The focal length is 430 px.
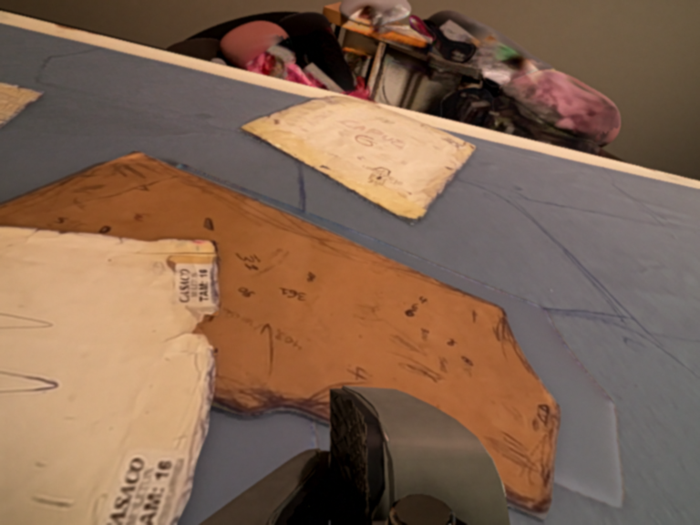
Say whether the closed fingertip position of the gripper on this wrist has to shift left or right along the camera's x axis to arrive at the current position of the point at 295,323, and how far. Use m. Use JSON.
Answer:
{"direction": "left", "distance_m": 0.027}

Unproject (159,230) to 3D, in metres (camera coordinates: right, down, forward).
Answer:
(-0.125, -0.021, 0.284)

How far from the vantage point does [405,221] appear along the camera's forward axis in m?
0.394

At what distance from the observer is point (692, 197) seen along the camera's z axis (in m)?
0.757

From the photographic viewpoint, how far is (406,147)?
0.545 m

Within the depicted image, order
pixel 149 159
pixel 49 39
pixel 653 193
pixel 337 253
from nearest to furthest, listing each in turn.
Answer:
pixel 337 253 → pixel 149 159 → pixel 49 39 → pixel 653 193

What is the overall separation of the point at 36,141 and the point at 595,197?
0.648m

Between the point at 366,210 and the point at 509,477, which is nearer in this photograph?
the point at 509,477

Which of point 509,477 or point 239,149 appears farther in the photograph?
point 239,149

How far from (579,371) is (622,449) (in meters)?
0.056

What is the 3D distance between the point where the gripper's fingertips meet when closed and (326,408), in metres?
0.110

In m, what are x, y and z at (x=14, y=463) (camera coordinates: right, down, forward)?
(-0.122, 0.073, 0.157)

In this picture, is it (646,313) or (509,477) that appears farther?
(646,313)

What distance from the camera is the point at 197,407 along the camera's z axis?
19.3cm

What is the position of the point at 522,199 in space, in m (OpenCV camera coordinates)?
(0.209, -0.077, 0.522)

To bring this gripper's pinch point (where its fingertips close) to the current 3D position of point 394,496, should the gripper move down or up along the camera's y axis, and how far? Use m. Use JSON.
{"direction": "up", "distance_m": 0.018}

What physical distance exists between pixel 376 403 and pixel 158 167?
33.0cm

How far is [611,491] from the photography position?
22.4 centimetres

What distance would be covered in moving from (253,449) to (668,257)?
527 mm

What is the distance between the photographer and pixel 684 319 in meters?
0.394

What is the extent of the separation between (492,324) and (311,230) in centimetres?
15.0

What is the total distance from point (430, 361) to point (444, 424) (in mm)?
196

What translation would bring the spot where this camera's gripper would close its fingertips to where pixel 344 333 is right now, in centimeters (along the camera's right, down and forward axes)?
(0.1, -0.8, 15.1)

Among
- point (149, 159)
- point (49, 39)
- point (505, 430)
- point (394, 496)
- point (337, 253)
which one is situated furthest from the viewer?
point (49, 39)

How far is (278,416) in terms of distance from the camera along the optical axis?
0.674 feet

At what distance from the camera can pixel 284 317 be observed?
254mm

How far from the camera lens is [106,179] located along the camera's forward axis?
0.312 metres
